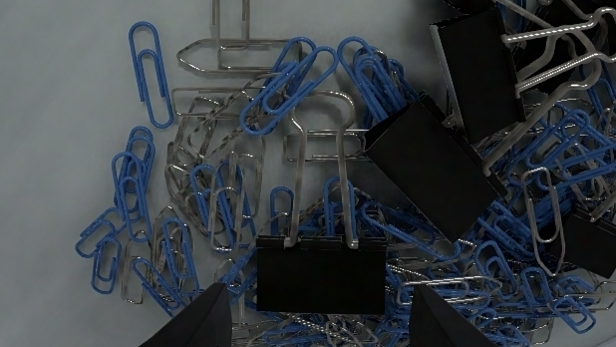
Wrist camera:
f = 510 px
(1) Determine whether the black binder clip at 289,282 or pixel 462,269 is closer to the gripper's fingertip.
Solution: The black binder clip at 289,282.
